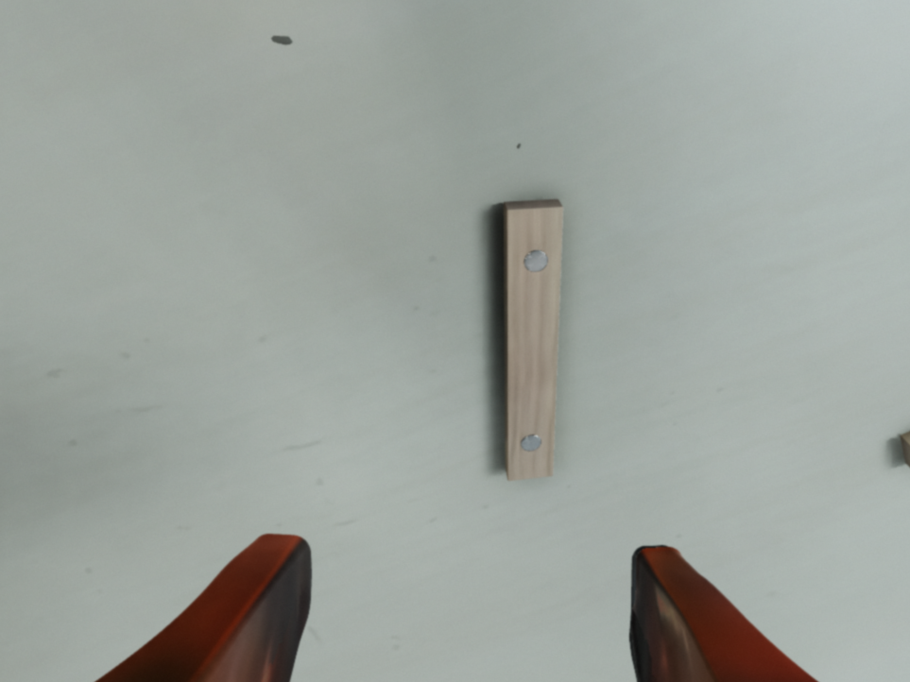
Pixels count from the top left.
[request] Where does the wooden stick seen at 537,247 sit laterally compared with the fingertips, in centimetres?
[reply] It's 2.1 centimetres right.
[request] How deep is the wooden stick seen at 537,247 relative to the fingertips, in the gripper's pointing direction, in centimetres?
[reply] Approximately 9.5 centimetres.
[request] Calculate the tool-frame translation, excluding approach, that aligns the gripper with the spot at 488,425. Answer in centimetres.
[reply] The gripper should go 0.6 centimetres right and 2.0 centimetres down.
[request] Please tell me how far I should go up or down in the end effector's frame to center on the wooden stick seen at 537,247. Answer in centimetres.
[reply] You'd move 5.0 centimetres up.
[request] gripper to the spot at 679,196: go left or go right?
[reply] Going by the photo, right.
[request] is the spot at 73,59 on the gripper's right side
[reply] No
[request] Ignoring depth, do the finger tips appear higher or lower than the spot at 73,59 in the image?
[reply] The finger tips are lower in the image.
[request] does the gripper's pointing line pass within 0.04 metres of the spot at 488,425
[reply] Yes
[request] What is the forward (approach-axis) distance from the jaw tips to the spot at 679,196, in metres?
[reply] 0.104 metres along the approach axis.
